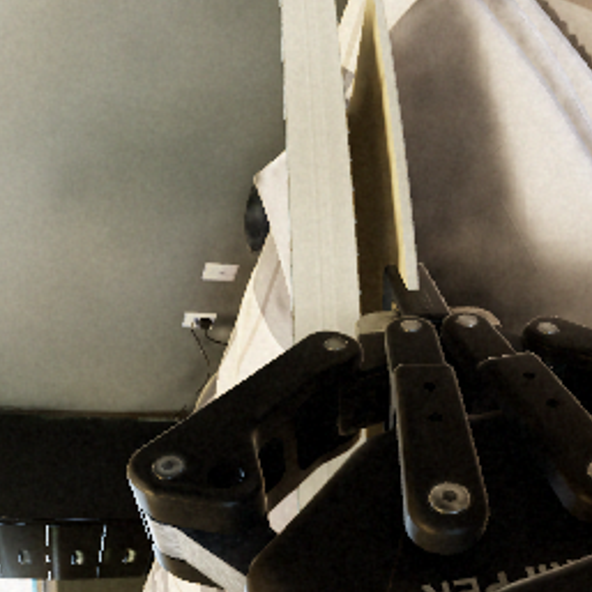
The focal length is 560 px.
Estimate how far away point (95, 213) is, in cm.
163.3
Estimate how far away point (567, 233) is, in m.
0.16
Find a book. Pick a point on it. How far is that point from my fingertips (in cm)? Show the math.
Where the fingertips would meet: pixel (402, 291), depth ≈ 17.1 cm
Book: pixel (339, 275), depth ≈ 15.0 cm
Ahead = object depth − fingertip depth = 15.0 − 17.1 = -2.1 cm
Right of the fingertips ≈ -2.2 cm
Down from the fingertips ≈ -0.5 cm
Total distance = √(ahead² + right² + down²) = √((-2.1)² + (-2.2)² + (-0.5)²) = 3.1 cm
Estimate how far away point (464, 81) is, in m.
0.20
